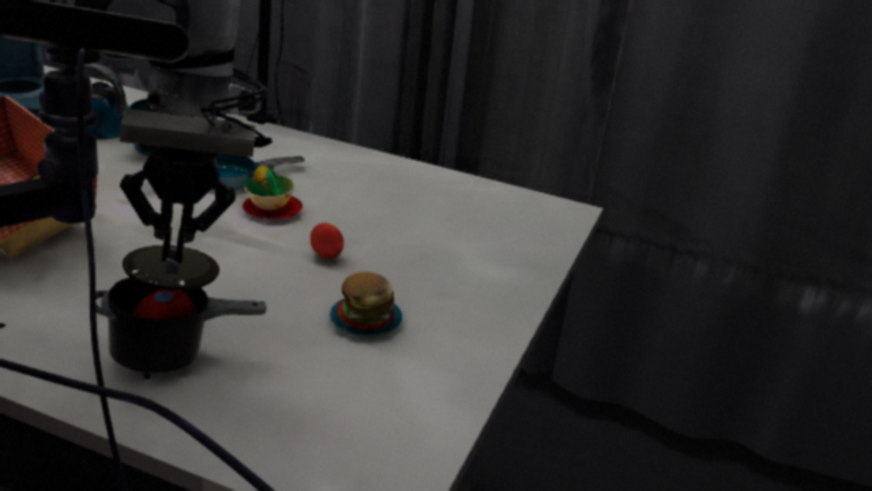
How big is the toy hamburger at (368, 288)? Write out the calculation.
Actual size ≈ 6.6 cm
Edges: (342, 288), (392, 288)
Size in the image = 392 − 342 = 50 px
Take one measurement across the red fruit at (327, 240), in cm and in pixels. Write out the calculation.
Actual size ≈ 5.2 cm
Edges: (327, 223), (327, 257)
Size in the image = 257 − 223 = 34 px
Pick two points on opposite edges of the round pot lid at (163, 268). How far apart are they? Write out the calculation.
Actual size ≈ 11.1 cm
Edges: (122, 268), (219, 268)
Size in the image = 219 − 122 = 97 px
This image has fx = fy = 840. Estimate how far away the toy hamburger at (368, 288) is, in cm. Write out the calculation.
Distance from the camera = focal length × actual size / size in the image = 840 × 6.6 / 50 = 110.9 cm
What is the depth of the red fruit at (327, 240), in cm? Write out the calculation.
Distance from the camera = focal length × actual size / size in the image = 840 × 5.2 / 34 = 128.5 cm
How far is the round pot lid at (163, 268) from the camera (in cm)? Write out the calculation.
Distance from the camera = focal length × actual size / size in the image = 840 × 11.1 / 97 = 96.1 cm
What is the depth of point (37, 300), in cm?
112.8
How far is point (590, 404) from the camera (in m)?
2.29
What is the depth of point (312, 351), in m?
1.09
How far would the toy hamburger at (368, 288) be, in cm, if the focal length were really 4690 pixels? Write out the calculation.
Distance from the camera = focal length × actual size / size in the image = 4690 × 6.6 / 50 = 619.1 cm
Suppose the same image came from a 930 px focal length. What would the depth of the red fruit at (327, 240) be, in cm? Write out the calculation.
Distance from the camera = focal length × actual size / size in the image = 930 × 5.2 / 34 = 142.2 cm
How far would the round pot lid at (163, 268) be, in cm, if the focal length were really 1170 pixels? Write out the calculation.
Distance from the camera = focal length × actual size / size in the image = 1170 × 11.1 / 97 = 133.9 cm
